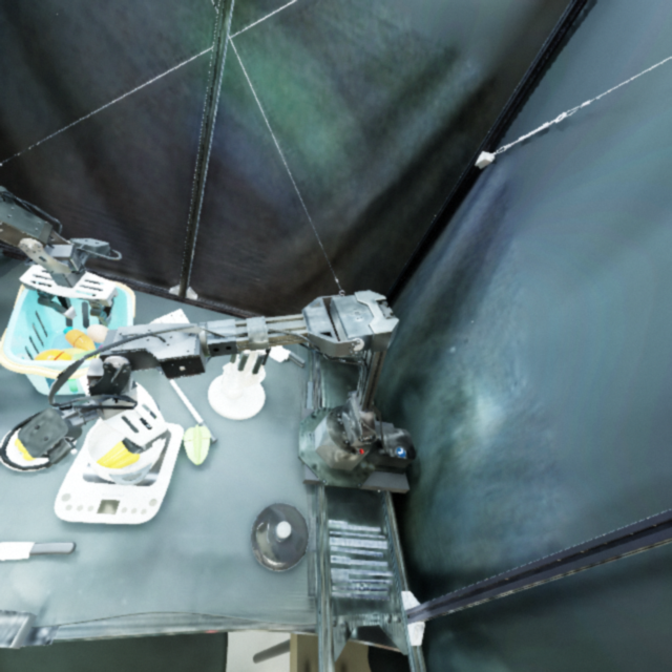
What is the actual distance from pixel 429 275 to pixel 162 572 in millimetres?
829

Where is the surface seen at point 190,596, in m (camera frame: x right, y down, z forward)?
(-0.230, 0.412, 0.494)

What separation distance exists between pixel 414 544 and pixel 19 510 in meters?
0.731

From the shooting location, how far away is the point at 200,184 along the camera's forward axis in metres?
0.735

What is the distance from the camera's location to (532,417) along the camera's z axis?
503 mm

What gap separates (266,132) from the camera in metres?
0.700

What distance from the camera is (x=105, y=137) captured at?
0.680m

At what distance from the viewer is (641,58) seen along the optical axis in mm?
477

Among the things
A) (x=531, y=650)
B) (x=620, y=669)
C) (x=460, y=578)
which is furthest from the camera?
(x=460, y=578)

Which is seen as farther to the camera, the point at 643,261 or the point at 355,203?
the point at 355,203

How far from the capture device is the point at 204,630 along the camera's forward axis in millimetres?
475

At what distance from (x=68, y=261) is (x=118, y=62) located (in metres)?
0.407

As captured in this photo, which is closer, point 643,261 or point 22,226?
point 643,261

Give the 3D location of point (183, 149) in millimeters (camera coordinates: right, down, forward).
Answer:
(-345, -421, 708)

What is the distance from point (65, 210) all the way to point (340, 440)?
34.22 inches

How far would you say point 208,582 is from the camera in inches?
20.30

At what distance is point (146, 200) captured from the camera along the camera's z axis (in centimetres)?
77.1
